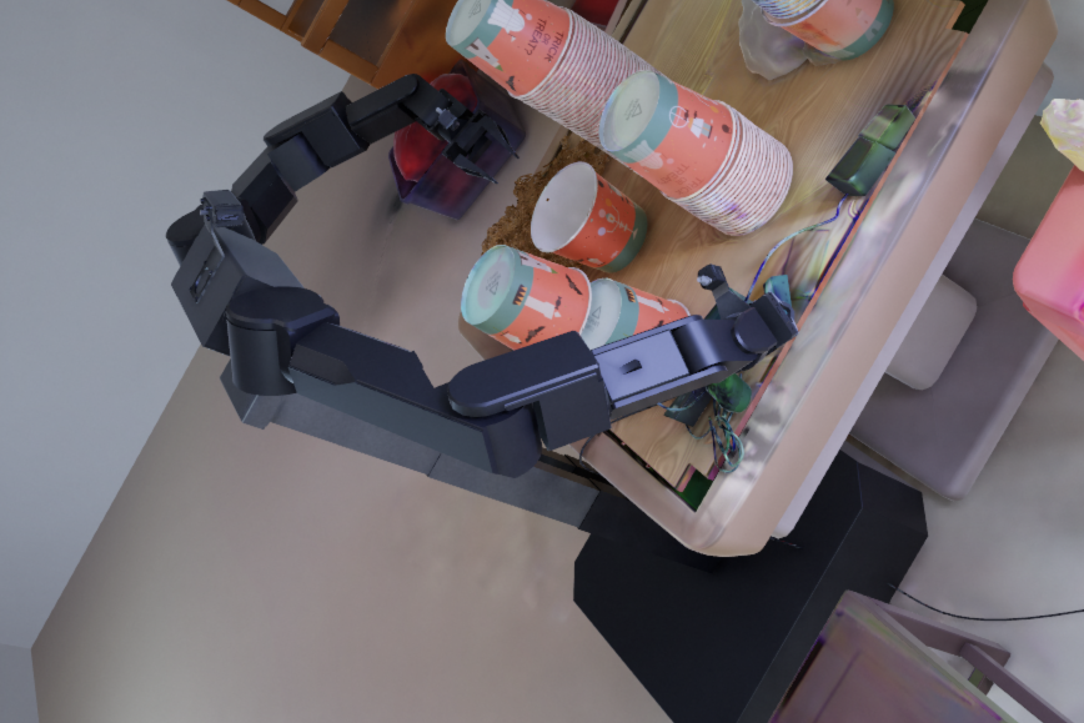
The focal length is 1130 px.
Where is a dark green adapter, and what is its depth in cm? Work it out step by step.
Location: (854, 171)
Edges: (841, 192), (906, 107)
Size in pixels = √((906 - 841)² + (192 - 107)²) = 107 px
Real size ≈ 14.6 cm
Distance from the camera = focal length · real size / size in pixels = 1130 · 14.6 / 107 = 154.2 cm
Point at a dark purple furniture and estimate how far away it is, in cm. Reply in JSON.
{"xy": [861, 649], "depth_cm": 167.8}
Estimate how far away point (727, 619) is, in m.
2.132
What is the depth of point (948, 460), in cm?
215.3
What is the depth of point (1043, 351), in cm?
211.5
